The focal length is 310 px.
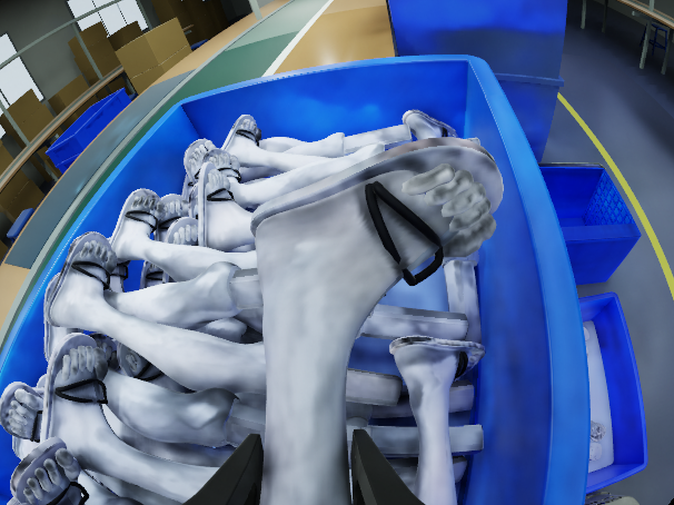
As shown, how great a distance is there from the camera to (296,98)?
15.33 inches

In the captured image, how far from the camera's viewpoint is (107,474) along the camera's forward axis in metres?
0.107

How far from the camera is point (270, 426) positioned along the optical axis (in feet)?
0.239

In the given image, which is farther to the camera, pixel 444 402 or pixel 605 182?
pixel 605 182

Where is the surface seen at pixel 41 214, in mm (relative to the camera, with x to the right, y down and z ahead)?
(-970, -104, 671)

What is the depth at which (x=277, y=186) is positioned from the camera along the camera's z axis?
266mm

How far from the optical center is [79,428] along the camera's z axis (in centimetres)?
11.5

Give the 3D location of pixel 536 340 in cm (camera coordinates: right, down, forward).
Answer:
(10.5, 4.8, 13.4)

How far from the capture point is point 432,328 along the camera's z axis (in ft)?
0.735

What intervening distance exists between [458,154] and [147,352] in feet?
0.664

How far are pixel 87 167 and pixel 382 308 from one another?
106.1 centimetres

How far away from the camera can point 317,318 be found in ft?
0.273

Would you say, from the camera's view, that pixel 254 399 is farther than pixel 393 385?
Yes

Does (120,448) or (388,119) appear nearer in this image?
(120,448)

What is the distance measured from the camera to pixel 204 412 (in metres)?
0.148

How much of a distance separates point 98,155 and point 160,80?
70.1cm

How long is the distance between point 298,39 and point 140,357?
3.989 ft
